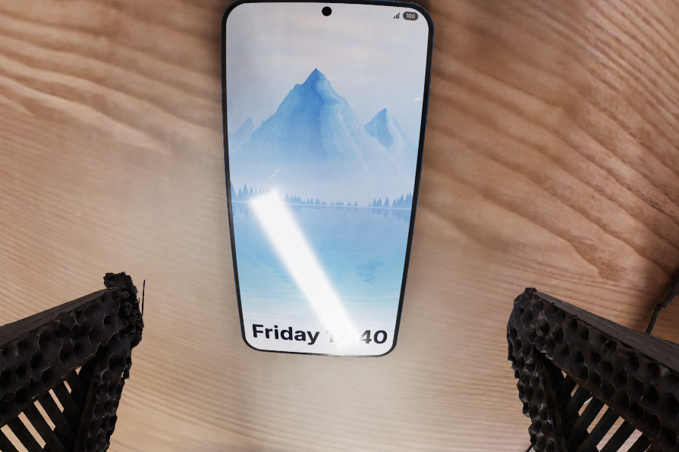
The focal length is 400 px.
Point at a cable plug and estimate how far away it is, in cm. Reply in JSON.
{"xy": [674, 286], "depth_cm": 18.7}
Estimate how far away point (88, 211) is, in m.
0.16
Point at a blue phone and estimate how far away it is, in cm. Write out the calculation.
Location: (327, 209)
Opposite edges: (224, 174), (420, 178)
Size in pixels = √((420 − 224)² + (178 − 174)²) = 196 px
Real size ≈ 7.5 cm
Distance = focal length × real size ÷ size in pixels = 400 × 7.5 ÷ 196 = 15.3 cm
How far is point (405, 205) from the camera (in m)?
0.15
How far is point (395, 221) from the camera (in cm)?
15.7
